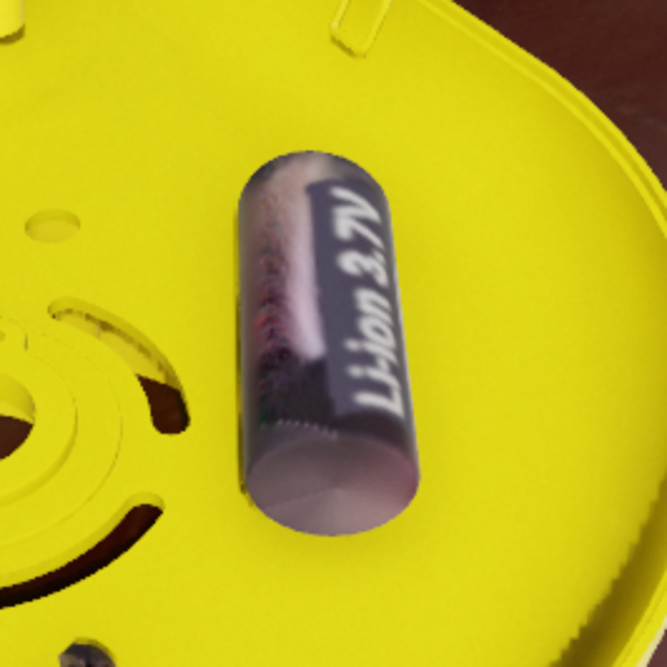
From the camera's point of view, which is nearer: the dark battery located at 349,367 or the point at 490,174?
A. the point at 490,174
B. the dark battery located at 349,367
B.
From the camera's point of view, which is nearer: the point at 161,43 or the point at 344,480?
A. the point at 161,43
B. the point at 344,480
B.
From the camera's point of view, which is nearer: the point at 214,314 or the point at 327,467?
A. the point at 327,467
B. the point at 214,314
A.
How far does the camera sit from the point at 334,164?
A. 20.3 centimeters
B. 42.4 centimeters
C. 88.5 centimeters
A.
